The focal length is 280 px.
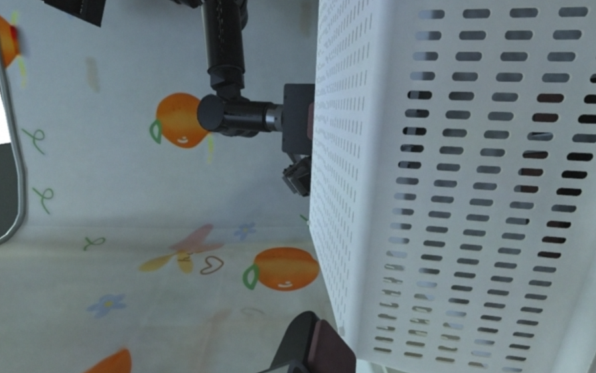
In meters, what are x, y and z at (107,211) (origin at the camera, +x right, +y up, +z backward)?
(-0.611, -0.081, -0.875)

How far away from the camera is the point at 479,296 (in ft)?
0.477

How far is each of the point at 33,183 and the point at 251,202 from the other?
0.682 metres

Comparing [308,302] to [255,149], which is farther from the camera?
[255,149]

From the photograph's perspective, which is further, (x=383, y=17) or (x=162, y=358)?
(x=162, y=358)

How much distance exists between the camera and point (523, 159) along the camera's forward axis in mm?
126

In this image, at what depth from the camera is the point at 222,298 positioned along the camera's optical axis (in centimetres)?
58.8

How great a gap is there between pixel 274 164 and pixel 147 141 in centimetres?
39.9

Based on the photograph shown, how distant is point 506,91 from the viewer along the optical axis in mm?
120

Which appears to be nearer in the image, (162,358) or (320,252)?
(320,252)

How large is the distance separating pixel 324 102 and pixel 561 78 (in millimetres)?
158

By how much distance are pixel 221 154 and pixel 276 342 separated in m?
0.587

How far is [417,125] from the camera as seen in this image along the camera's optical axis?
0.420 ft

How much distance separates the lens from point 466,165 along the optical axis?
0.130 metres

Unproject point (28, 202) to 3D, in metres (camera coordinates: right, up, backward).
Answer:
(-0.847, -0.051, -0.850)

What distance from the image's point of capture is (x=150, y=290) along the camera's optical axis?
593 mm

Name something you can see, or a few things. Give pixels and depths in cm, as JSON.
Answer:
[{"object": "white basket", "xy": [344, 149], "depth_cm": 17.6}]

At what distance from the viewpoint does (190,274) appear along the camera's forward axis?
64.0 cm
